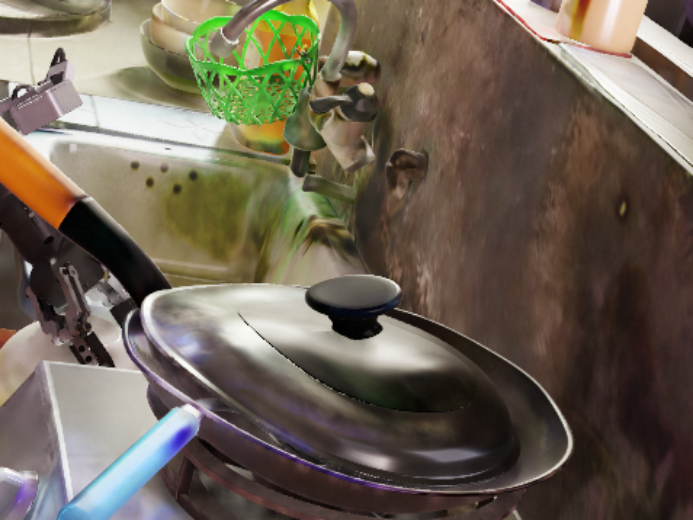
Prompt: What's the as-the-crow-flies distance from the wok lid located at (x=355, y=371) to the point at (x=345, y=260)? In cm, please.
Response: Approx. 72 cm.

Prompt: Which object, the point at (x=352, y=35) or the wok lid located at (x=355, y=371), has more distance to the camera?
Response: The point at (x=352, y=35).

Prompt: In terms of distance to the camera, which is greater: the point at (x=35, y=246) or the point at (x=448, y=352)?
Response: The point at (x=35, y=246).

Prompt: Work out how far the point at (x=342, y=295) is from the camera's viewpoint. In cm, please.
Response: Approx. 98 cm.

Prompt: Does the point at (x=345, y=260) or the point at (x=390, y=346) sit farther from the camera?
Response: The point at (x=345, y=260).

Prompt: Estimate the real-world distance between the point at (x=390, y=346) and the point at (x=448, y=352). In cm, please.
Response: Approx. 6 cm.

Prompt: depth of the point at (x=18, y=145)
In cm, please.
Response: Approx. 105 cm.

